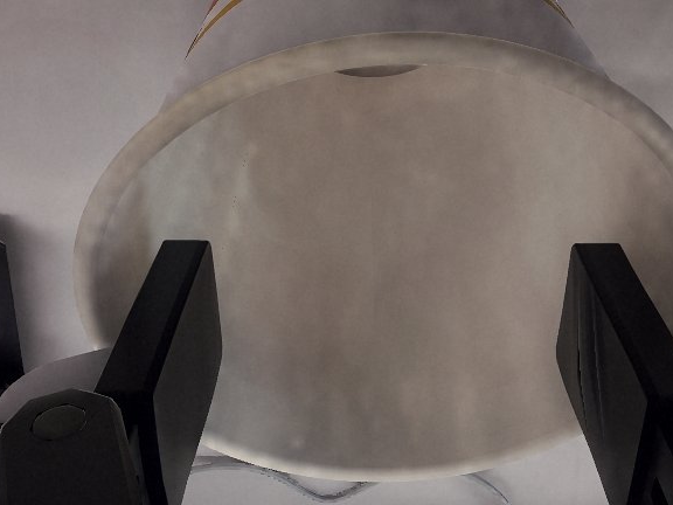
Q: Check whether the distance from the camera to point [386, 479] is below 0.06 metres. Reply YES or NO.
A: NO
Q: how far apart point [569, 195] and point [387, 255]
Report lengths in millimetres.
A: 42 millimetres
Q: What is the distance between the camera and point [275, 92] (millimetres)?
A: 194 millimetres
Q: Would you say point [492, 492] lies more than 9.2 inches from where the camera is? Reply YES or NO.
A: YES
